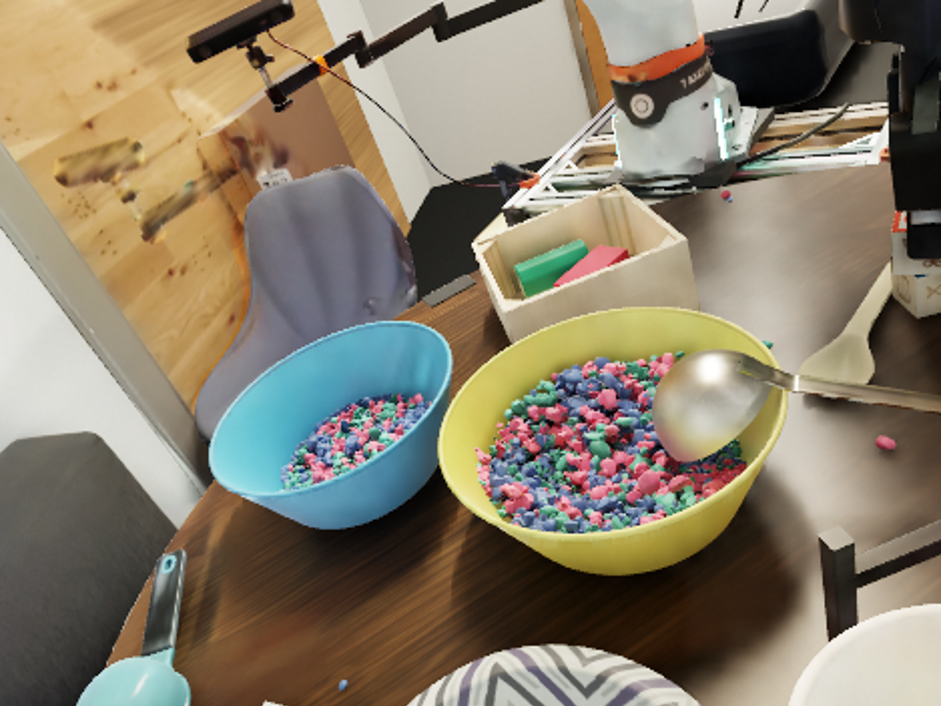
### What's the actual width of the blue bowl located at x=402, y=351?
161mm

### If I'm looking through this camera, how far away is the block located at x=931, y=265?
400mm

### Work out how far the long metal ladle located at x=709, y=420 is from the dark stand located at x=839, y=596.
117mm

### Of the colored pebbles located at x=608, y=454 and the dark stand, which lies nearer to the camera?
the dark stand

